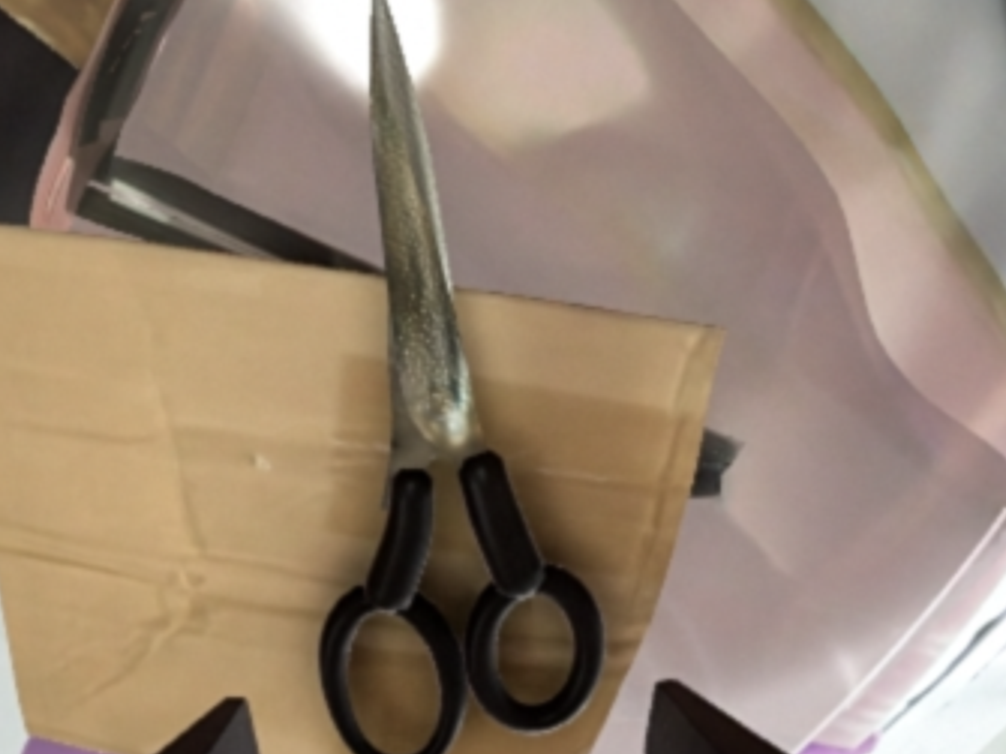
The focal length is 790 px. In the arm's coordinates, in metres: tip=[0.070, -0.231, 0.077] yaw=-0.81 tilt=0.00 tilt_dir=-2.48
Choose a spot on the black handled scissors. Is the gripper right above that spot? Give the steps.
Black handled scissors: pixel (412, 220)
Where the gripper would land: (440, 474)
Error right in the image ~ -0.004 m
Error up in the image ~ 0.057 m
Image right, in the arm's axes = (cos(yaw), sin(yaw)) = (cos(-0.81), sin(-0.81)) = (0.689, -0.724)
Image up, in the arm's axes = (-sin(yaw), cos(yaw)) = (0.724, 0.689)
Move = error right * image right + error up * image up = -0.004 * (0.689, -0.724) + 0.057 * (0.724, 0.689) = (0.039, 0.042) m
Target = tip + move = (0.070, -0.231) + (0.039, 0.042) = (0.109, -0.189) m
Distance to move = sqrt(0.039**2 + 0.042**2) = 0.057 m
Lined up (within 0.02 m)? 0.057 >= 0.02, so no
